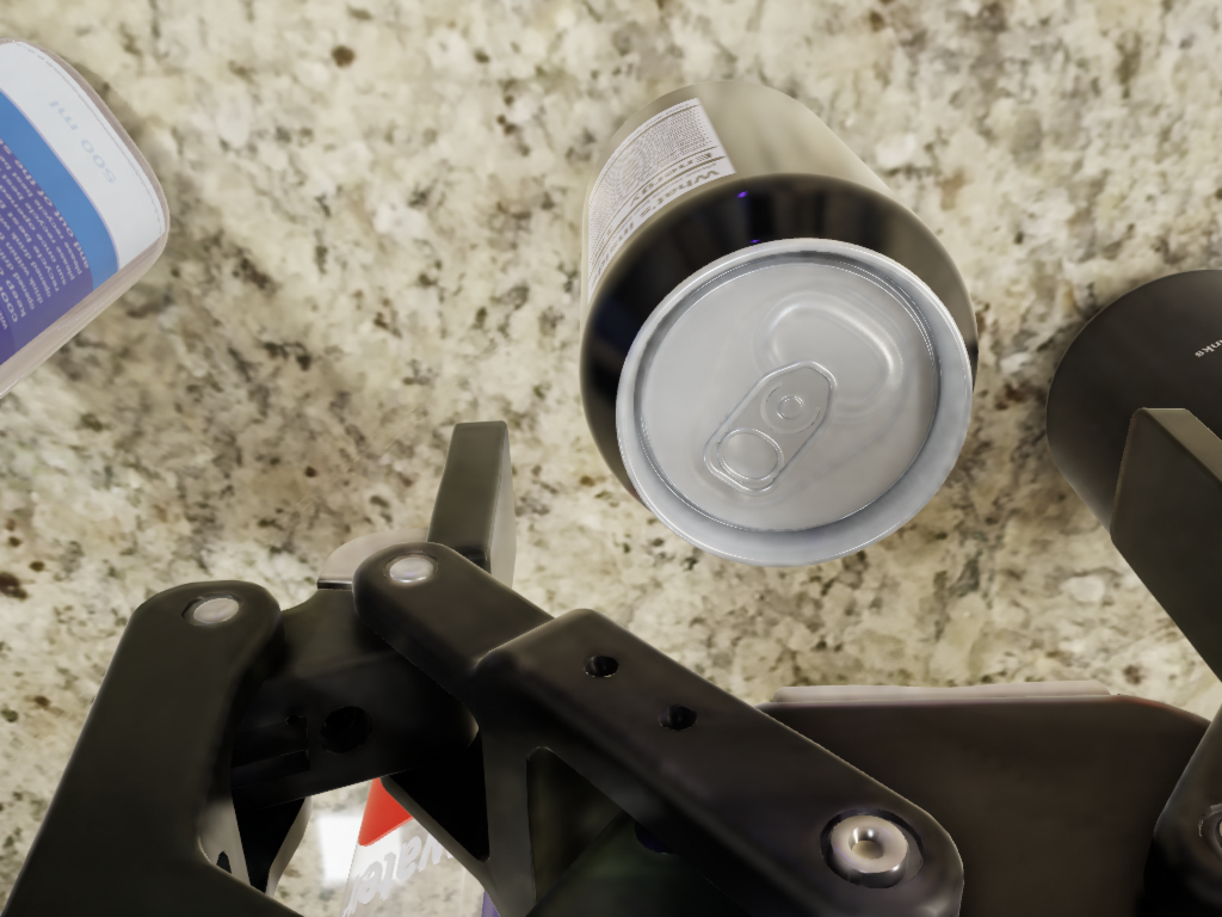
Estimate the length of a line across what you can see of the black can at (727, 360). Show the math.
Actual size: about 6.3 cm
Opposite edges: (613, 475), (894, 194)
Size in pixels = sqrt((894 - 613)^2 + (475 - 194)^2) = 397 px
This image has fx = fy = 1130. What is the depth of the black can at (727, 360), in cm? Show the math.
Depth = focal length * actual size / size in pixels = 1130 * 6.3 / 397 = 17.9 cm
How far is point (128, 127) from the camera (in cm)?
27.2
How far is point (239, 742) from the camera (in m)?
0.110
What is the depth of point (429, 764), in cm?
11.9
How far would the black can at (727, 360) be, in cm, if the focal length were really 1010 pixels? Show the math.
Depth = focal length * actual size / size in pixels = 1010 * 6.3 / 397 = 16.0 cm
